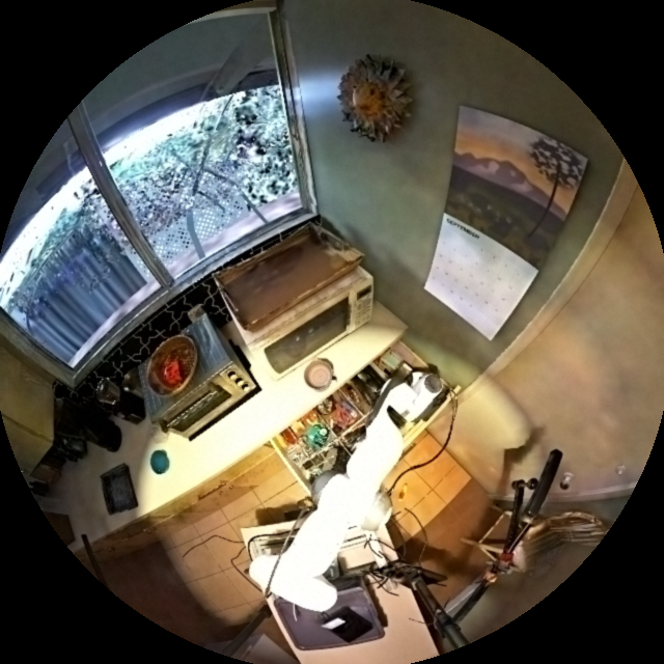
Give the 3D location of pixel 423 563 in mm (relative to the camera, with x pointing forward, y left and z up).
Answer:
(1020, -672, -1698)

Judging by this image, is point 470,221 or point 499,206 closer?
point 499,206

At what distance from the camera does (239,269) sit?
910 mm

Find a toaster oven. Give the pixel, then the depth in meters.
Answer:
(237,385), 0.842 meters

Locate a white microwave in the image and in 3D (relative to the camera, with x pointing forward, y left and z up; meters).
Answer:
(336, 312), at (0.873, -0.017, 0.071)

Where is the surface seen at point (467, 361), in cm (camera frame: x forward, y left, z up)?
(83.9, -54.9, -12.0)

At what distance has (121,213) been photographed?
0.539 m

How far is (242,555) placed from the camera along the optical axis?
1.137 metres

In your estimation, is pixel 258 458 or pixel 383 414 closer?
pixel 383 414

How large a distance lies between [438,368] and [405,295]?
1.323ft

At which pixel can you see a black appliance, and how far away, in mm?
[98,423], 712 mm

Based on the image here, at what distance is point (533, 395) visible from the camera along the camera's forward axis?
0.606 meters

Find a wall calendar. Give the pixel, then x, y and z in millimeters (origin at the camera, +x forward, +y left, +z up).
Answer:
[538,185], at (283, -432, 306)

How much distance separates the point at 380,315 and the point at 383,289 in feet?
0.424

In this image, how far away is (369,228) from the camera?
88.0 centimetres

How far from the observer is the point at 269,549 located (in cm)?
68.3

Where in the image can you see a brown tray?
[313,265]

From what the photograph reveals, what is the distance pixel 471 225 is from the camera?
0.501 m

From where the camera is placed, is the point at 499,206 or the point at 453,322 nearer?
the point at 499,206

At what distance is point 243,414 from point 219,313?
0.526m

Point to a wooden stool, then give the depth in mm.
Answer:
(521, 518), 783 mm

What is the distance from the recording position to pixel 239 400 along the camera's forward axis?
93.8 centimetres

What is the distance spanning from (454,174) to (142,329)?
4.265 ft
